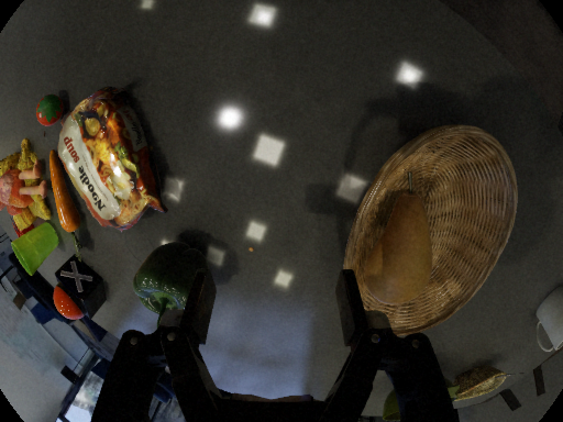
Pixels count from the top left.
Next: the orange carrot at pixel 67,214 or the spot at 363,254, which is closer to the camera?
spot at 363,254
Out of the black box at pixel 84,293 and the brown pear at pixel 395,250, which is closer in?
brown pear
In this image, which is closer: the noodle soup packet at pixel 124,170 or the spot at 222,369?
noodle soup packet at pixel 124,170
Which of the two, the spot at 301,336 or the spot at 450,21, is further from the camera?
spot at 301,336
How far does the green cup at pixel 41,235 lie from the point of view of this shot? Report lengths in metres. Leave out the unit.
0.297
